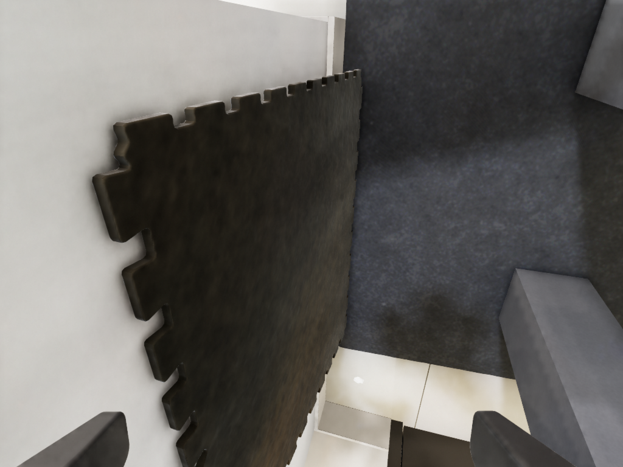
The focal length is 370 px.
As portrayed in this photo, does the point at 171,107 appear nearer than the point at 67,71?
No

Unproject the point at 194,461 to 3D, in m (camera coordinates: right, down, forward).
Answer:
(-0.101, 0.198, 0.318)

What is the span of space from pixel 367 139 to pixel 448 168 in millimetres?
174

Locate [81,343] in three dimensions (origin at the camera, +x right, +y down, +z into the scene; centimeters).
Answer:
(-12.1, 5.8, 19.3)

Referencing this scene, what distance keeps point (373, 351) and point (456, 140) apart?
600mm

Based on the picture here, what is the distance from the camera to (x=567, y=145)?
0.667 m

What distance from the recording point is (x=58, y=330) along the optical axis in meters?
0.178

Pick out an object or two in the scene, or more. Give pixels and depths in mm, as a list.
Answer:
- black mat (260, 276): 387 mm

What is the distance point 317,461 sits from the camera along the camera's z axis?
1012 millimetres

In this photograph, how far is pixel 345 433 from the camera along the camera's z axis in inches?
42.42

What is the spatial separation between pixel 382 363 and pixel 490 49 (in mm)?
802

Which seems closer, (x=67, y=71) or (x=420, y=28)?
(x=67, y=71)

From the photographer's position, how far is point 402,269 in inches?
34.37

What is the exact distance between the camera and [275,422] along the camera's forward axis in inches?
20.66

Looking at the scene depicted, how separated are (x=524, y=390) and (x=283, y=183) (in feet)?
1.943

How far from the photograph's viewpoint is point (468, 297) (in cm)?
86.2

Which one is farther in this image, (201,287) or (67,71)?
(201,287)

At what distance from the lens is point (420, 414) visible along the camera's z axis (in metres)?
1.087
